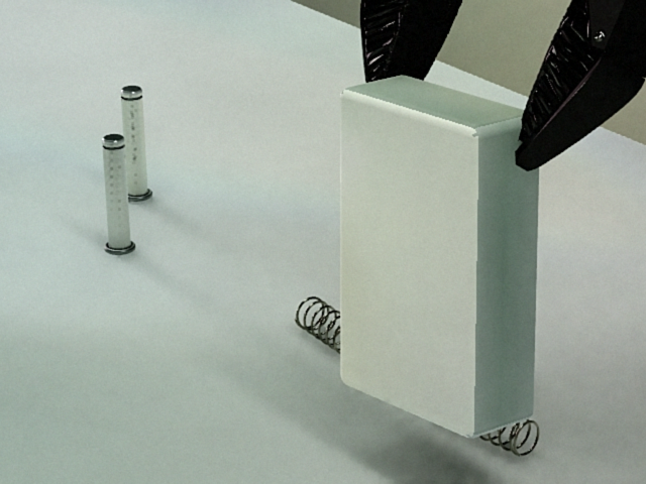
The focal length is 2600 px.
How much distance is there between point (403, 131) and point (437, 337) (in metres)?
0.079

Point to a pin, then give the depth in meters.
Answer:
(115, 202), 1.227 meters

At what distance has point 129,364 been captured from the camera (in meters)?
1.129

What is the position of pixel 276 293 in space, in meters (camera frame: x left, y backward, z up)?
(0.022, -1.192, -0.024)

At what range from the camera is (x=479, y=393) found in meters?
0.978

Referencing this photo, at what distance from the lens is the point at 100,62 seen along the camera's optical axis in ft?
4.880

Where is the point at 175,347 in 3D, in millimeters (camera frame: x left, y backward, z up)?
(65, -1143, -46)

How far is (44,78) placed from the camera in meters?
1.465

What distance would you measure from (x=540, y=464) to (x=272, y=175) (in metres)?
0.331

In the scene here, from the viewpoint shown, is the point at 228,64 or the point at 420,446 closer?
the point at 420,446

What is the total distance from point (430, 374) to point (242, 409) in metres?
0.122

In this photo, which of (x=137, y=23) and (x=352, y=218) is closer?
(x=352, y=218)

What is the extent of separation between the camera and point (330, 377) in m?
1.113

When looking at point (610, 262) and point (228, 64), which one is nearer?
point (610, 262)

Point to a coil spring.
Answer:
[304,327]

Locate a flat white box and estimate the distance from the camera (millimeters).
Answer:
[448, 169], 959 millimeters

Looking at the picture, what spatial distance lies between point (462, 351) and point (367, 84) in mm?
112

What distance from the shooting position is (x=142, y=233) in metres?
1.260

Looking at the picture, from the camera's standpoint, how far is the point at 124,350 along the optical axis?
114.2cm

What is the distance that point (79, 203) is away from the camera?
4.254 ft
